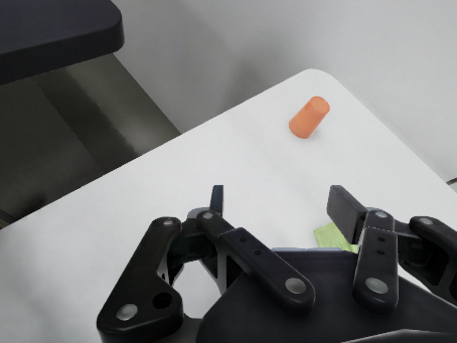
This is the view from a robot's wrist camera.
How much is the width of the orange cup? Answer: 35 mm.
